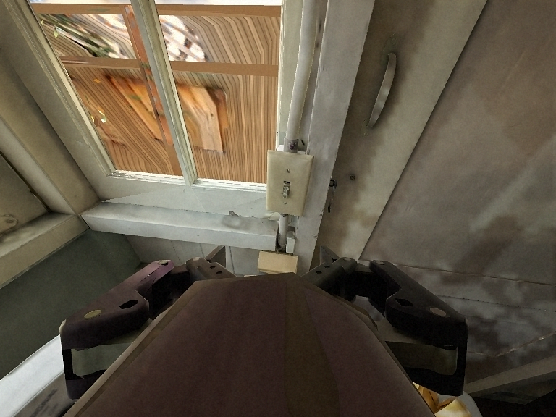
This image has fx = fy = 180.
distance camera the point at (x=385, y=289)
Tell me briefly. 106 millimeters or so.
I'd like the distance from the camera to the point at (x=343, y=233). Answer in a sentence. It's roughly 415 millimeters from the lens.
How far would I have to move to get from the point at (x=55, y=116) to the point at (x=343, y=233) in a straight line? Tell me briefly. 600 millimeters
